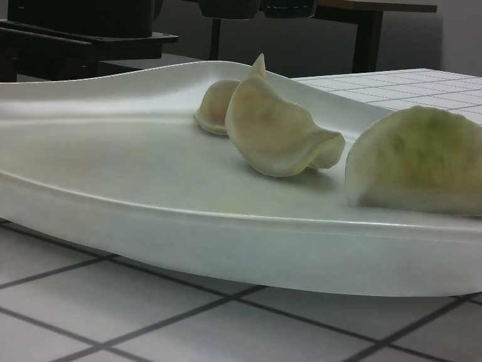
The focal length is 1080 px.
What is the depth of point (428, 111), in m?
0.345
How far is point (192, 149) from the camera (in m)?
0.401
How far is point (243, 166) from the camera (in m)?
0.378
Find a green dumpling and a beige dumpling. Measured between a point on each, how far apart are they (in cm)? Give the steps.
Green dumpling: pixel (413, 142), depth ≈ 34.4 cm
Beige dumpling: pixel (296, 142), depth ≈ 35.9 cm
Gap in the image plane ≈ 3.6 cm
Depth gap = 35.9 − 34.4 = 1.5 cm
Distance = √(gap in the image plane² + depth gap²) = √(3.6² + 1.5²) = 3.9 cm
